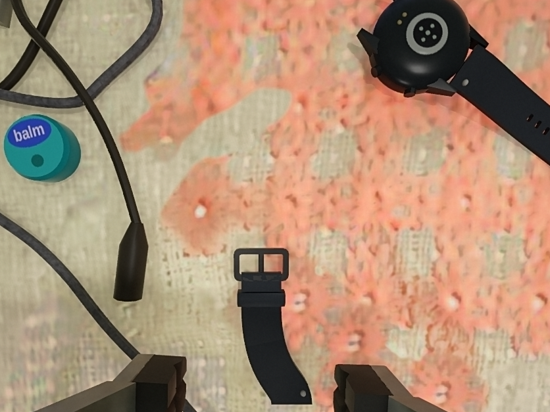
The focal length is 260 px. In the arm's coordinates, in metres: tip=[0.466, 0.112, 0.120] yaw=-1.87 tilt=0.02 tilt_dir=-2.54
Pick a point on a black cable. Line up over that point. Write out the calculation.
Black cable: pixel (133, 259)
Going straight down, the gripper lands at: (258, 318)
Error right in the image ~ -0.063 m
Error up in the image ~ 0.030 m
Image right, in the arm's axes = (cos(yaw), sin(yaw)) = (cos(-1.87), sin(-1.87)) = (-0.295, -0.956)
Image up, in the arm's axes = (-sin(yaw), cos(yaw)) = (0.956, -0.295)
Move = error right * image right + error up * image up = -0.063 * (-0.295, -0.956) + 0.030 * (0.956, -0.295) = (0.047, 0.051) m
Target = tip + move = (0.466, 0.112) + (0.047, 0.051) = (0.513, 0.163) m
Distance to move = sqrt(0.047**2 + 0.051**2) = 0.069 m
Lined up already (within 0.02 m)? 0.069 >= 0.02, so no
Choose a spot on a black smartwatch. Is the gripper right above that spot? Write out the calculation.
Black smartwatch: pixel (416, 20)
Going straight down, the gripper lands at: (258, 318)
Error right in the image ~ 0.067 m
Error up in the image ~ 0.146 m
Image right, in the arm's axes = (cos(yaw), sin(yaw)) = (cos(-1.87), sin(-1.87)) = (-0.295, -0.956)
Image up, in the arm's axes = (-sin(yaw), cos(yaw)) = (0.956, -0.295)
Move = error right * image right + error up * image up = 0.067 * (-0.295, -0.956) + 0.146 * (0.956, -0.295) = (0.120, -0.107) m
Target = tip + move = (0.466, 0.112) + (0.120, -0.107) = (0.586, 0.005) m
Distance to move = sqrt(0.120**2 + (-0.107)**2) = 0.161 m
Lined up (within 0.02 m)? 0.161 >= 0.02, so no
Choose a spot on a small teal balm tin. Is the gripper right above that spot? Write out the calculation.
Small teal balm tin: pixel (56, 154)
Going straight down, the gripper lands at: (258, 318)
Error right in the image ~ -0.100 m
Error up in the image ~ 0.079 m
Image right, in the arm's axes = (cos(yaw), sin(yaw)) = (cos(-1.87), sin(-1.87)) = (-0.295, -0.956)
Image up, in the arm's axes = (-sin(yaw), cos(yaw)) = (0.956, -0.295)
Move = error right * image right + error up * image up = -0.100 * (-0.295, -0.956) + 0.079 * (0.956, -0.295) = (0.105, 0.072) m
Target = tip + move = (0.466, 0.112) + (0.105, 0.072) = (0.571, 0.184) m
Distance to move = sqrt(0.105**2 + 0.072**2) = 0.127 m
Lined up (within 0.02 m)? 0.127 >= 0.02, so no
